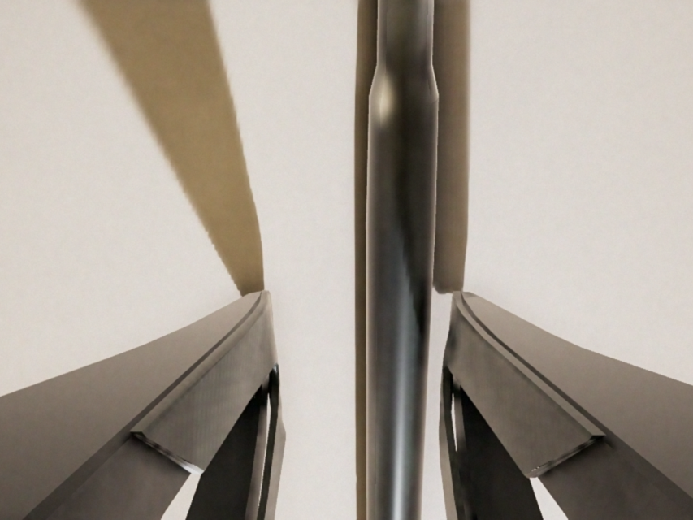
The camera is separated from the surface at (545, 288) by 112 mm.
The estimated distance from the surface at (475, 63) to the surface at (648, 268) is 43 mm.
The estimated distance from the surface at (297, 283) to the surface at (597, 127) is 50 mm.
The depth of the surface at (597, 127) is 100 mm.
